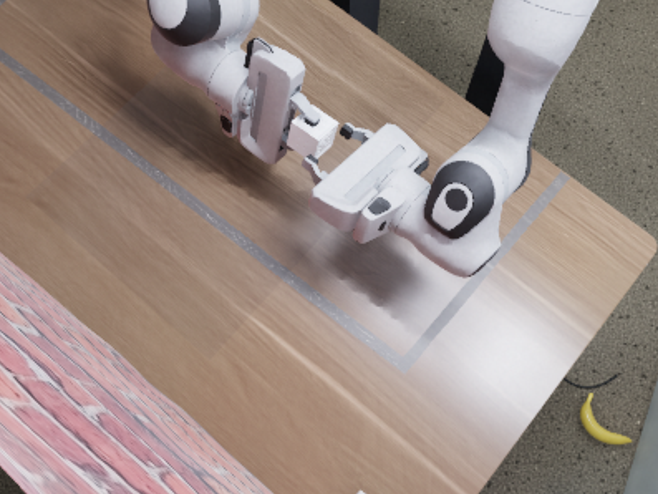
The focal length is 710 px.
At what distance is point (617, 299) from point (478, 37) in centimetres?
145.0

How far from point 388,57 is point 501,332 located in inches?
21.70

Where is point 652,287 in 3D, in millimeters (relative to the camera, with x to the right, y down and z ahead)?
(993, 125, 2129)

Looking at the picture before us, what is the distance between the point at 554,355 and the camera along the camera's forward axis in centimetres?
115.7

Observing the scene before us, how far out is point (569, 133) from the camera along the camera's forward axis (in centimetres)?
228.5

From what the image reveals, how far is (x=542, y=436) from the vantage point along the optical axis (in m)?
2.003

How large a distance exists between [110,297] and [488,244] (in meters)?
0.638

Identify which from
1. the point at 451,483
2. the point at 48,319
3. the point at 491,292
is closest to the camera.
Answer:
the point at 48,319

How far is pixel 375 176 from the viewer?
3.359 feet

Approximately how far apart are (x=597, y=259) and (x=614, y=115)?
1.279 meters

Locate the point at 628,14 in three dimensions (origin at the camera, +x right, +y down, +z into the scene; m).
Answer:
(1.034, -0.802, 2.415)

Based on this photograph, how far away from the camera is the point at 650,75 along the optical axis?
234.4cm

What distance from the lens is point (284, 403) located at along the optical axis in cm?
114.1

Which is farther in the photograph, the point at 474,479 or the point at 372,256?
the point at 372,256

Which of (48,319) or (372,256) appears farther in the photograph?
(372,256)

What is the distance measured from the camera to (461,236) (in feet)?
3.117

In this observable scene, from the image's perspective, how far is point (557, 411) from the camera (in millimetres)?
2023
